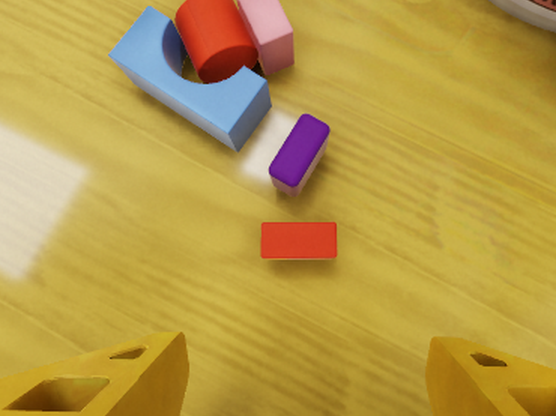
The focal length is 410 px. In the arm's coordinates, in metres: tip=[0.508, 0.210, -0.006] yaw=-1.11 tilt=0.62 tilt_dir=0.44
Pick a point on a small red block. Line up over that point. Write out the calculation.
Small red block: at (314, 235)
Where the gripper would land: (302, 309)
Error right in the picture ~ 0.004 m
Error up in the picture ~ 0.030 m
Picture right, in the arm's axes = (cos(yaw), sin(yaw)) = (cos(-1.11), sin(-1.11)) = (0.445, -0.896)
Picture up, in the arm's axes = (-sin(yaw), cos(yaw)) = (0.896, 0.445)
Move = error right * picture right + error up * picture up = 0.004 * (0.445, -0.896) + 0.030 * (0.896, 0.445) = (0.029, 0.010) m
New position = tip + move = (0.508, 0.210) + (0.029, 0.010) = (0.537, 0.220) m
Distance to move = sqrt(0.029**2 + 0.010**2) = 0.031 m
Already lined up (within 0.02 m)? 0.031 >= 0.02, so no
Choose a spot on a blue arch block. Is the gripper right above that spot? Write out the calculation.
Blue arch block: at (229, 119)
Where the gripper would land: (302, 309)
Error right in the picture ~ -0.031 m
Error up in the picture ~ 0.077 m
Picture right, in the arm's axes = (cos(yaw), sin(yaw)) = (cos(-1.11), sin(-1.11)) = (0.445, -0.896)
Picture up, in the arm's axes = (-sin(yaw), cos(yaw)) = (0.896, 0.445)
Move = error right * picture right + error up * picture up = -0.031 * (0.445, -0.896) + 0.077 * (0.896, 0.445) = (0.055, 0.062) m
New position = tip + move = (0.508, 0.210) + (0.055, 0.062) = (0.563, 0.272) m
Distance to move = sqrt(0.055**2 + 0.062**2) = 0.083 m
Lined up (within 0.02 m)? 0.083 >= 0.02, so no
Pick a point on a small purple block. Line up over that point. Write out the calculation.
Small purple block: at (298, 159)
Where the gripper would land: (302, 309)
Error right in the picture ~ -0.002 m
Error up in the picture ~ 0.060 m
Picture right, in the arm's axes = (cos(yaw), sin(yaw)) = (cos(-1.11), sin(-1.11)) = (0.445, -0.896)
Picture up, in the arm's axes = (-sin(yaw), cos(yaw)) = (0.896, 0.445)
Move = error right * picture right + error up * picture up = -0.002 * (0.445, -0.896) + 0.060 * (0.896, 0.445) = (0.053, 0.028) m
New position = tip + move = (0.508, 0.210) + (0.053, 0.028) = (0.561, 0.238) m
Distance to move = sqrt(0.053**2 + 0.028**2) = 0.060 m
Already lined up (within 0.02 m)? 0.060 >= 0.02, so no
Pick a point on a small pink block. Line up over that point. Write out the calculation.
Small pink block: at (265, 3)
Where the gripper would land: (302, 309)
Error right in the picture ~ -0.018 m
Error up in the picture ~ 0.128 m
Picture right, in the arm's axes = (cos(yaw), sin(yaw)) = (cos(-1.11), sin(-1.11)) = (0.445, -0.896)
Picture up, in the arm's axes = (-sin(yaw), cos(yaw)) = (0.896, 0.445)
Move = error right * picture right + error up * picture up = -0.018 * (0.445, -0.896) + 0.128 * (0.896, 0.445) = (0.107, 0.073) m
New position = tip + move = (0.508, 0.210) + (0.107, 0.073) = (0.615, 0.283) m
Distance to move = sqrt(0.107**2 + 0.073**2) = 0.130 m
Already lined up (within 0.02 m)? 0.130 >= 0.02, so no
